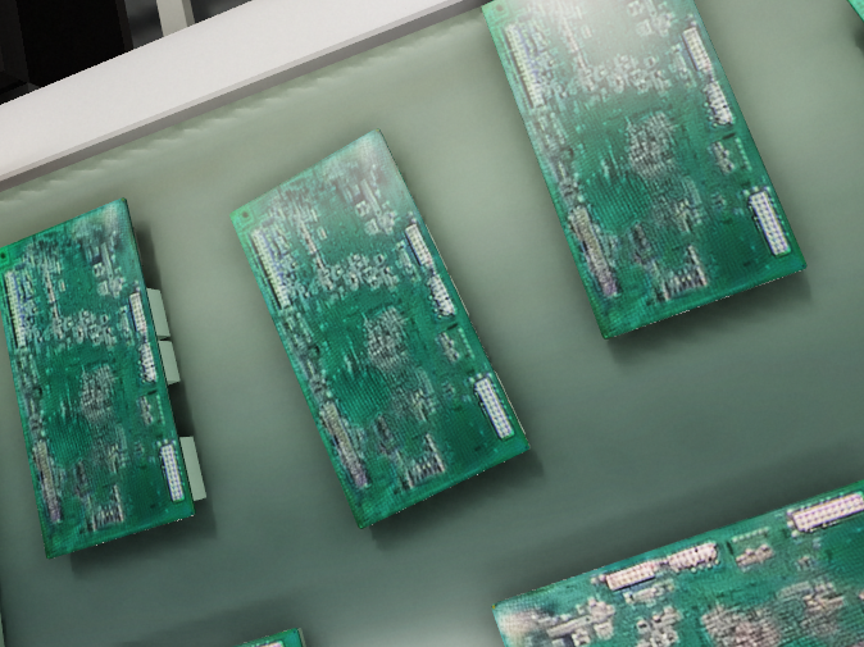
Can u tell how long the green circuit board at x=365, y=332 is
Give it in millimeters. Digits only.
164
How far should the jaws open to grab the green circuit board at x=365, y=332? Give it in millimeters. Digits only.
87
What's the distance to the green circuit board at x=365, y=332 from the camera position? Give it in millimeters. Digits only.
395
